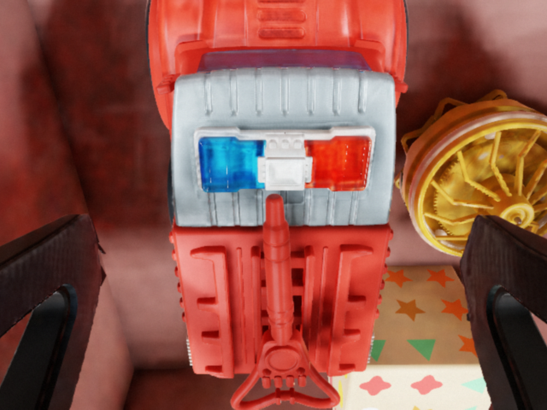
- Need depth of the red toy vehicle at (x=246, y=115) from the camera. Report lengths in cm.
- approximately 7.2 cm
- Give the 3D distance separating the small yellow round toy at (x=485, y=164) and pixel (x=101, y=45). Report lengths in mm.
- approximately 117 mm
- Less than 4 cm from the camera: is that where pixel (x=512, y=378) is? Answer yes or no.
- no
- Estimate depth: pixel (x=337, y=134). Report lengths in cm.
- approximately 7.1 cm
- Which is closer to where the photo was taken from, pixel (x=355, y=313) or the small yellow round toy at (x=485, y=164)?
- pixel (x=355, y=313)
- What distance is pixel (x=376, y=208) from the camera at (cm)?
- approximately 8.1 cm
